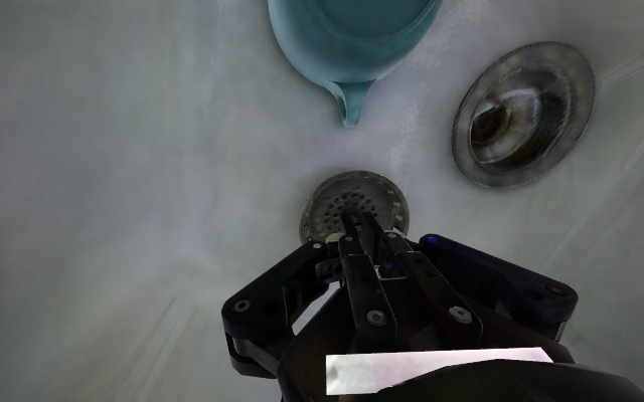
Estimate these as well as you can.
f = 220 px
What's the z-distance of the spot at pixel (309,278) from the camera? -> 119 millimetres
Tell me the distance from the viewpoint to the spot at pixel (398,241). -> 118 millimetres
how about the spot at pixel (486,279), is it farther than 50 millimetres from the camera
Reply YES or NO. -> YES
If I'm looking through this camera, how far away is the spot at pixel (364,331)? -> 65 millimetres
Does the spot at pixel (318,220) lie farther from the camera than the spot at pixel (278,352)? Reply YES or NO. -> YES
